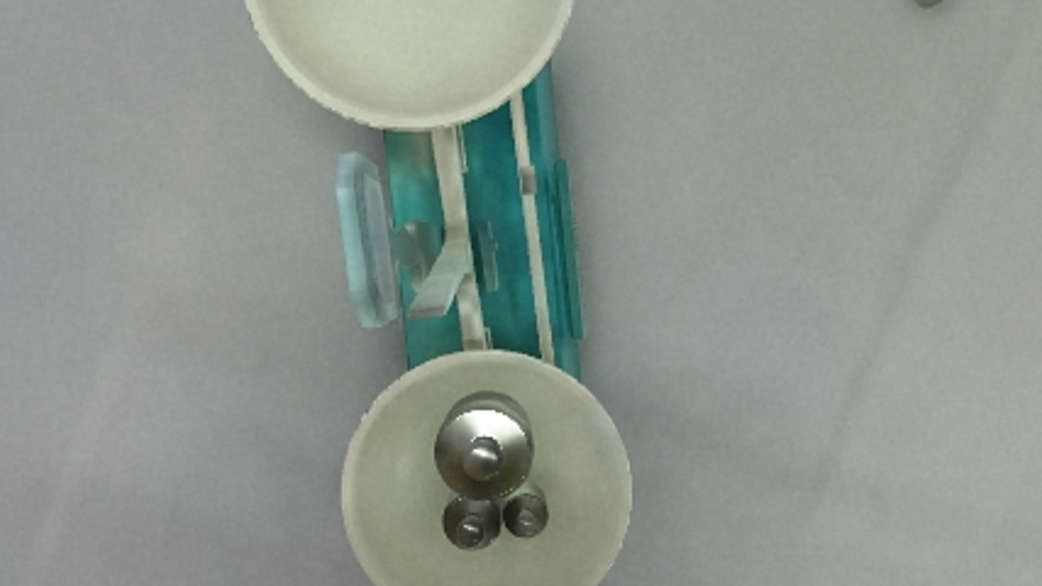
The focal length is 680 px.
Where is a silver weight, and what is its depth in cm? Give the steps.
Position in the image: (484, 462)
Endpoints: (484, 390), (484, 502)
Size in pixels = 502 − 390 = 112 px
Real size ≈ 2.6 cm
Distance = focal length × real size / size in pixels = 680 × 2.6 / 112 = 15.8 cm
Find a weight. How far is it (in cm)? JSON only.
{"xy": [523, 511], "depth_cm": 16.6}
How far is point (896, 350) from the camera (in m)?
0.25
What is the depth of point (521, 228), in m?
0.22
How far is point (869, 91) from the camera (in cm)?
24.4
